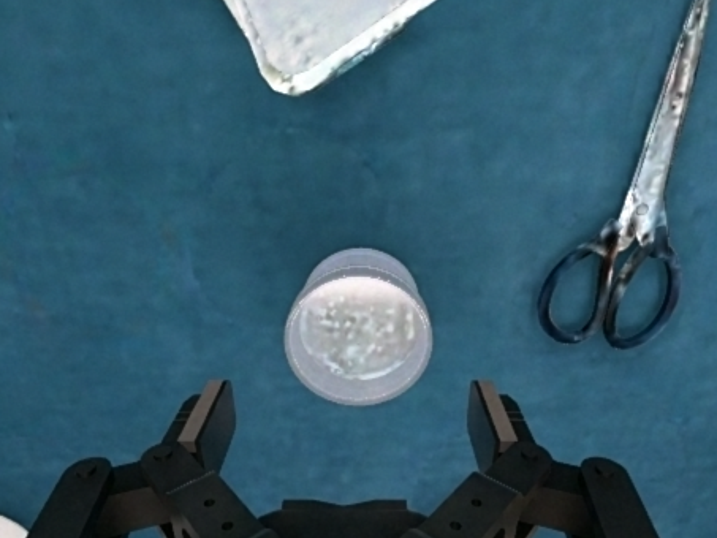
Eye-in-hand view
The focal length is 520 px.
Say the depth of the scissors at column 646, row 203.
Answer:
231 millimetres.
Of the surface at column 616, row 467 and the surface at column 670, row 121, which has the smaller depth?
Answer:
The surface at column 616, row 467.
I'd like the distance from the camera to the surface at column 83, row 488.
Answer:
125 millimetres.
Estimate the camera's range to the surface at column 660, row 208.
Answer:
232 millimetres.
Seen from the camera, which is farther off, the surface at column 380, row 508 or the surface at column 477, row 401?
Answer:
The surface at column 477, row 401.
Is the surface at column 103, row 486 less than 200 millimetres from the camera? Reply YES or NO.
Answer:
YES.
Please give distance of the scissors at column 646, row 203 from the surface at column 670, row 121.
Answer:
34 millimetres.
